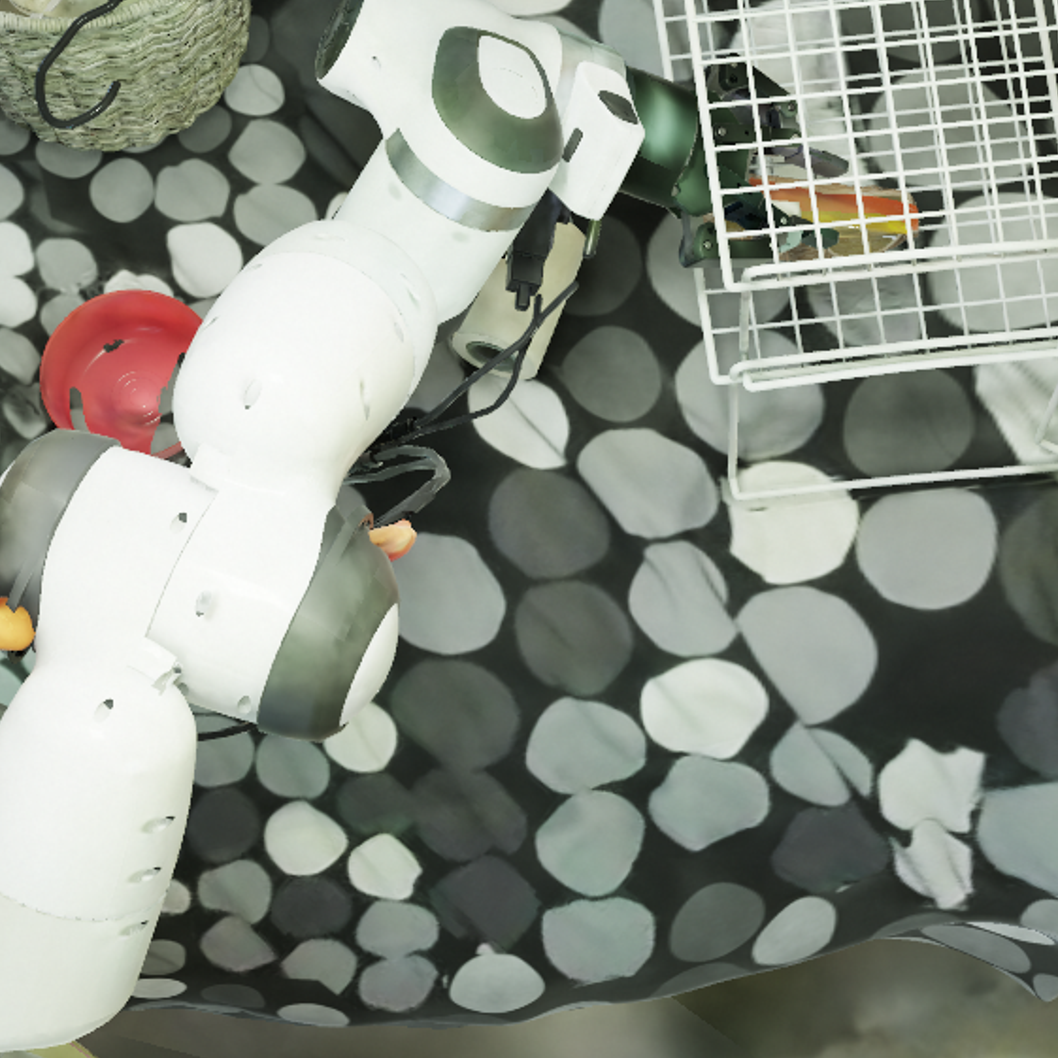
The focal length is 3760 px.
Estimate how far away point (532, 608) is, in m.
2.497
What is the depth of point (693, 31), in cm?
224.6
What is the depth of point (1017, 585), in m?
2.536
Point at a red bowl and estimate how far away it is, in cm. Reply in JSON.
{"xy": [125, 315], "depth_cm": 251.2}
